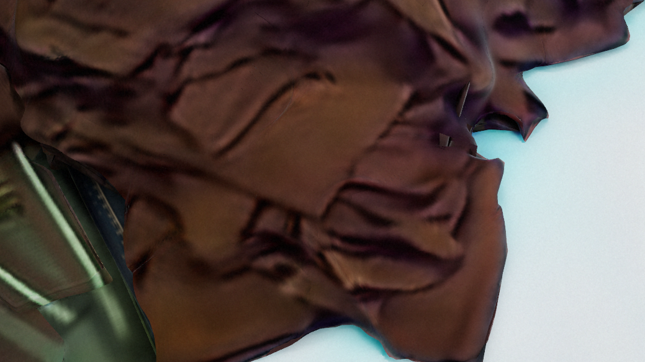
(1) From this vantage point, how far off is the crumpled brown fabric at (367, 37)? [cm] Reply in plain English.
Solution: Maybe 39.3 cm.
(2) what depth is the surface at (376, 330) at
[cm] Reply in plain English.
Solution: Approximately 35.1 cm.
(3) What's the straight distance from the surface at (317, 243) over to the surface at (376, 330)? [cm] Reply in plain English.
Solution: Close to 5.2 cm.
